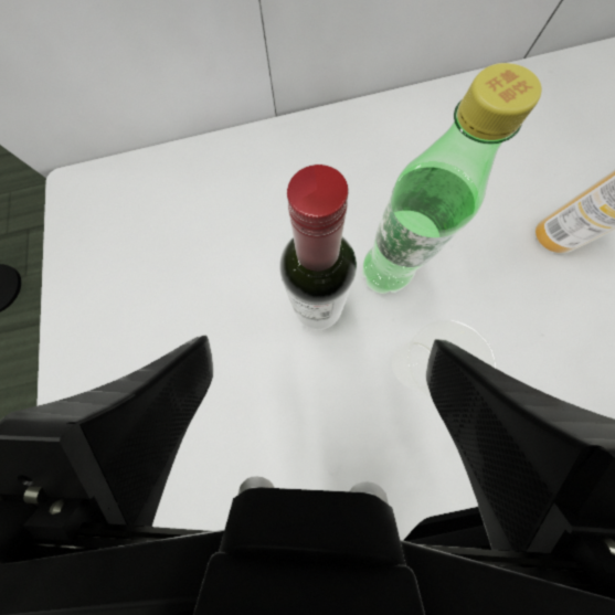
**Question:** What's the camera's distance to the orange juice bottle located at column 601, row 210?
**Answer:** approx. 28.8 cm

**Question:** What distance separates point column 16, row 41 from the green soda bottle located at column 453, row 169?
**Answer:** approx. 46.6 cm

**Question:** Please give distance of point column 614, row 154 from the wine bottle located at column 325, row 268.
**Answer:** approx. 50.3 cm

